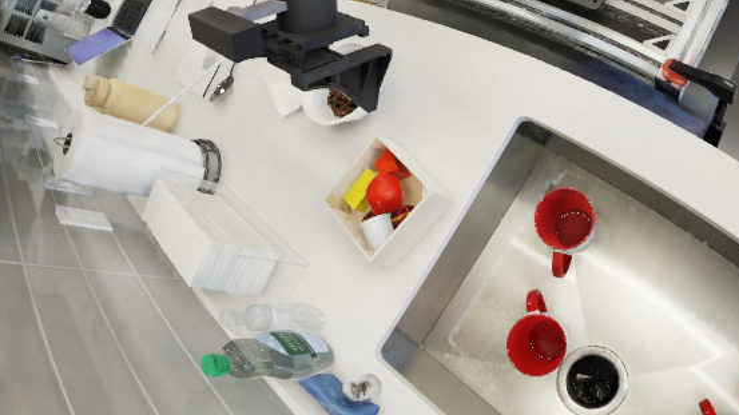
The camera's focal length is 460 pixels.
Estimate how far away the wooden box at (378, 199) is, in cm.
67.2
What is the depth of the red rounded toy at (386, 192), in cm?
63.7
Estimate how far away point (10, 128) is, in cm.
90.4
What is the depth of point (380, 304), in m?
0.686
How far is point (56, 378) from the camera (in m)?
0.422
